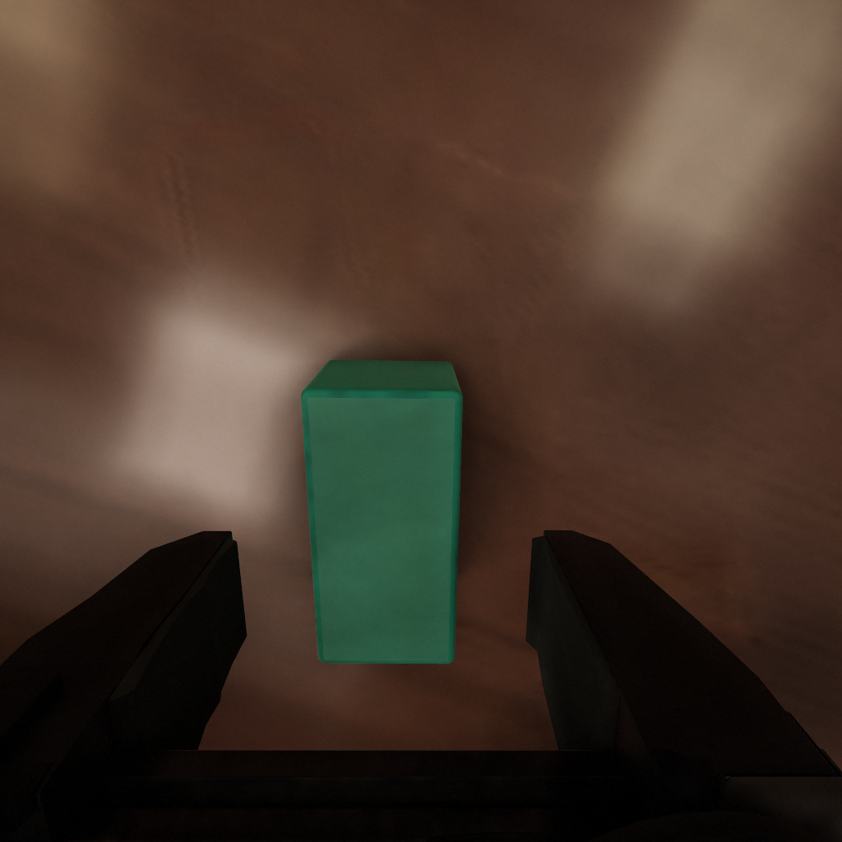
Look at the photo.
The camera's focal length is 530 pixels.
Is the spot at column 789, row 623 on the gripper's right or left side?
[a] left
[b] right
b
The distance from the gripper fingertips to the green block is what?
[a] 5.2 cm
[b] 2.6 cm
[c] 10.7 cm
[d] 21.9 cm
b
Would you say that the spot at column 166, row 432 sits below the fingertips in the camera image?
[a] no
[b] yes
a
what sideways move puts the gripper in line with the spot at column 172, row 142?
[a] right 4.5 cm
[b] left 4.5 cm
b
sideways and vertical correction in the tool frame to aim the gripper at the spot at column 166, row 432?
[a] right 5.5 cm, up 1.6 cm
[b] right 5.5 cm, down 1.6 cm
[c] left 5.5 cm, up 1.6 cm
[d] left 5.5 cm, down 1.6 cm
c
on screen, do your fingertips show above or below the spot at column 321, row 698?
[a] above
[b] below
a
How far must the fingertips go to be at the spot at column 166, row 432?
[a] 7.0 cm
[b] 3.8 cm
a
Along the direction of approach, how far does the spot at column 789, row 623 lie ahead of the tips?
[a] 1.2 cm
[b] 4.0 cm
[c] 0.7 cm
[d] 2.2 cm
b
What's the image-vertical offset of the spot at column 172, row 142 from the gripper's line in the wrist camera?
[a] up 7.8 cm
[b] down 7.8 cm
a
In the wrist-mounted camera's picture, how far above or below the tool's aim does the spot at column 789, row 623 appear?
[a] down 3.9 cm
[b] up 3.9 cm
a
